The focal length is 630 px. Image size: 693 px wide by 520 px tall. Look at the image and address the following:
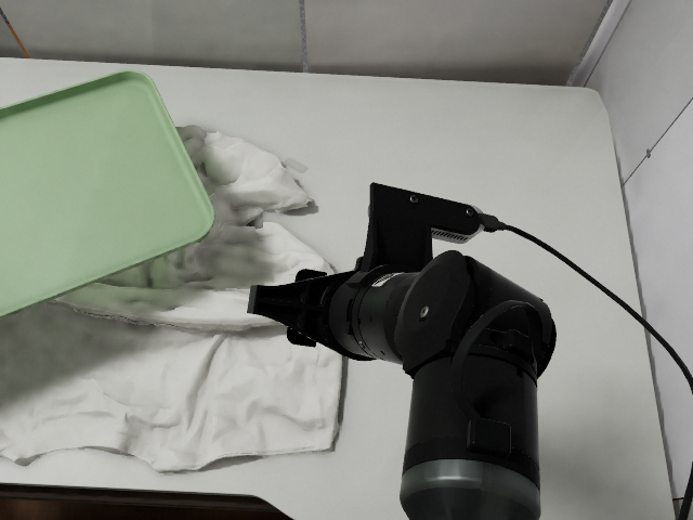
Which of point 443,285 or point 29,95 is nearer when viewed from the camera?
point 443,285

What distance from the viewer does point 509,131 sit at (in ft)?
2.834

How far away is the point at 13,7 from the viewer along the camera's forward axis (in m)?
0.831

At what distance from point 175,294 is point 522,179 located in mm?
466

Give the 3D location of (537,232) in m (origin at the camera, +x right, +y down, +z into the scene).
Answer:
(0.243, -0.035, 0.798)

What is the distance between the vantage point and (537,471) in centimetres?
25.4

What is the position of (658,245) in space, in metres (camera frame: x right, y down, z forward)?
(0.372, -0.017, 0.748)

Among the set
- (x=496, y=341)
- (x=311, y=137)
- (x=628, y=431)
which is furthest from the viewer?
(x=311, y=137)

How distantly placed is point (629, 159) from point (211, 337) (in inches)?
23.03

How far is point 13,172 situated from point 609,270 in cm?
71.1

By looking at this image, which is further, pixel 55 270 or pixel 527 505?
pixel 55 270

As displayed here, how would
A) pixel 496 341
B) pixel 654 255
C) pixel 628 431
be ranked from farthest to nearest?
pixel 654 255
pixel 628 431
pixel 496 341

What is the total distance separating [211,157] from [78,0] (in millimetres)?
266

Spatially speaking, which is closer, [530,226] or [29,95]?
[530,226]

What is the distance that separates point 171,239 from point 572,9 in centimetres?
60.3

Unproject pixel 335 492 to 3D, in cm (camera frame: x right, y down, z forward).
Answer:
(-1.2, 24.5, 66.1)

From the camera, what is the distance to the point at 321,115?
0.868 metres

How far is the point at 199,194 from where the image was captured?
696mm

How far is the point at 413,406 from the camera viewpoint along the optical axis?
27.9cm

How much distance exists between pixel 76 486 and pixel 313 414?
0.853 ft

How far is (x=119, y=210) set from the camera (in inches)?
27.04

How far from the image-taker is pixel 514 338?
276mm

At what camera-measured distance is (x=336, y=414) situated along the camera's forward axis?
684mm
